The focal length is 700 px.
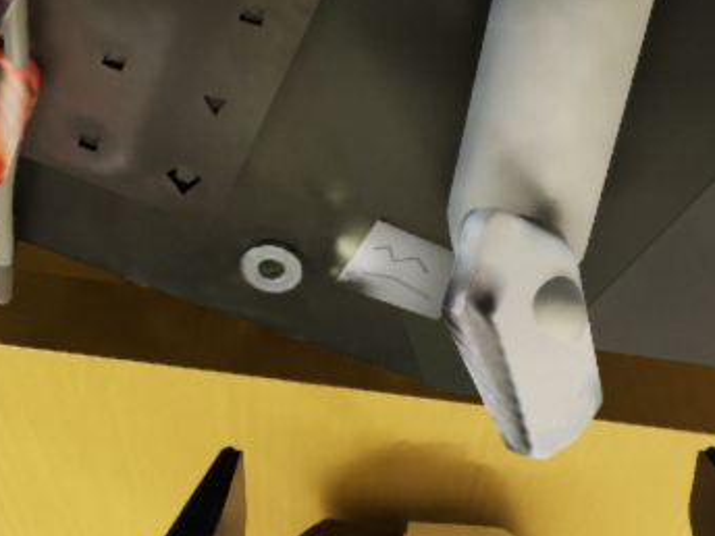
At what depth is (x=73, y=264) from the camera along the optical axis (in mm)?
376

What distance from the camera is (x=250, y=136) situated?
0.589 feet

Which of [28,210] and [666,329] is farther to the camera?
[666,329]

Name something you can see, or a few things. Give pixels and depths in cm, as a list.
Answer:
- washer (258, 254): 21.5 cm
- handheld controller (526, 246): 15.2 cm

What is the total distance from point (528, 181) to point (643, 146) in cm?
5.1

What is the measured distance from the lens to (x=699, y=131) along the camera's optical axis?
188 millimetres

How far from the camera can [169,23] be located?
161mm

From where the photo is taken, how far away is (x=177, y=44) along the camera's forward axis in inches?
6.45

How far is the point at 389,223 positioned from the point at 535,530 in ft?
0.648

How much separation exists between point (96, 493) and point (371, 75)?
0.234 meters

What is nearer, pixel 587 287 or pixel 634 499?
pixel 587 287

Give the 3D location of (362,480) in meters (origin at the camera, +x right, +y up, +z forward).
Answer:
(0.002, -0.092, 0.305)

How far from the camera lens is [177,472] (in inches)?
11.92

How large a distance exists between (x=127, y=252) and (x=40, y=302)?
73mm

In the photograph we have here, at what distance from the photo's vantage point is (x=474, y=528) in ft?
1.008

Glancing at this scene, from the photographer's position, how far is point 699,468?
98 millimetres

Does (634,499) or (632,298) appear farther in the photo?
(632,298)

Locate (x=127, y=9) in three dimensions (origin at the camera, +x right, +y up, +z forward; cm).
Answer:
(-5.2, 5.9, 15.9)
